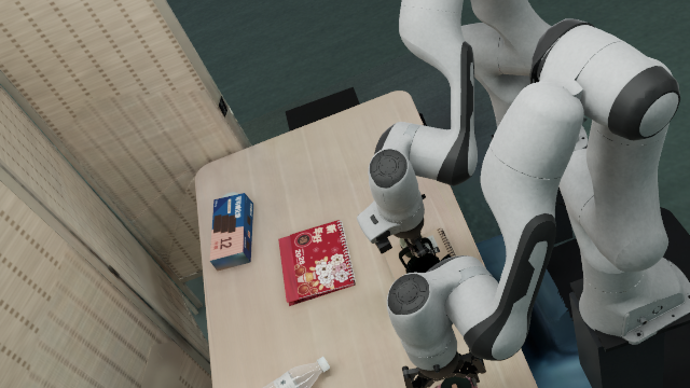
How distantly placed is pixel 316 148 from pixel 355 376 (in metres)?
0.748

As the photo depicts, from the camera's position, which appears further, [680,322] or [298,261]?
[298,261]

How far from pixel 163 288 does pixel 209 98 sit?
2.182ft

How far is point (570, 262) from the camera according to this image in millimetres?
2229

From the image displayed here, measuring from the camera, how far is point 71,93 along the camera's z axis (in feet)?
6.460

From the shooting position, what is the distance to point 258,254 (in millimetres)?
1896

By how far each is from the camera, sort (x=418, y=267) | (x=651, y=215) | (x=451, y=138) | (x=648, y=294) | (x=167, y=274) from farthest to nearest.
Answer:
(x=167, y=274)
(x=418, y=267)
(x=648, y=294)
(x=451, y=138)
(x=651, y=215)

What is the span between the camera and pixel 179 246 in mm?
2477

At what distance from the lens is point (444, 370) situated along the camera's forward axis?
1217mm

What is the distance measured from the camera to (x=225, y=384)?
1.670 meters

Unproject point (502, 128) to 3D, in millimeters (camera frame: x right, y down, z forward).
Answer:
(218, -90, 992)

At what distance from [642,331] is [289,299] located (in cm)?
79.3

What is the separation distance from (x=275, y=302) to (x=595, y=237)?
847mm

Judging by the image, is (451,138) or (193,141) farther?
(193,141)

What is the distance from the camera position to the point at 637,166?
1104 mm

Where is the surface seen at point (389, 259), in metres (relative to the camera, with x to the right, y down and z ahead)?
(0.108, 0.158, 1.738)

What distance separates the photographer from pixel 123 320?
1835mm
